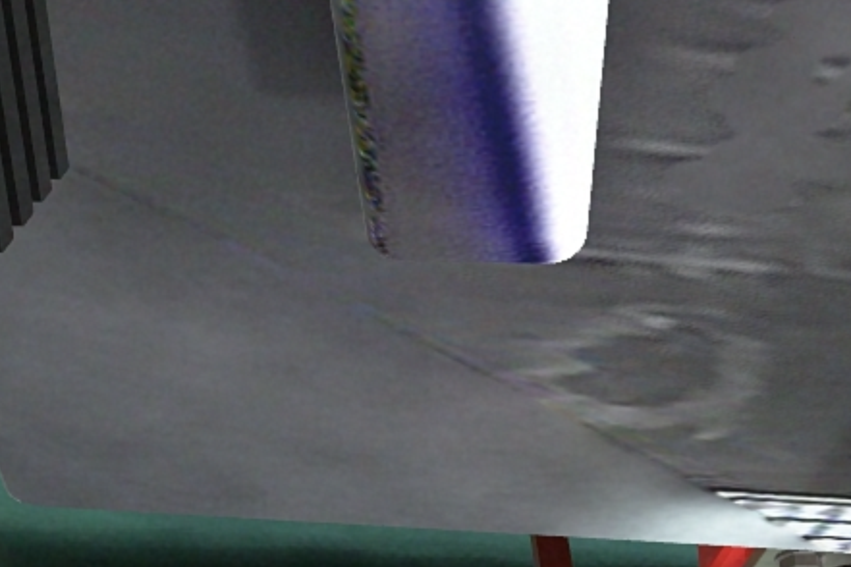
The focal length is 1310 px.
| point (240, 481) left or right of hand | left |
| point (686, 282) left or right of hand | right |
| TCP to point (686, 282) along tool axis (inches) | 3.5 |
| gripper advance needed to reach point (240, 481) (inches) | 5.0 |
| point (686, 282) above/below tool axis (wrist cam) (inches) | 2.9 down |
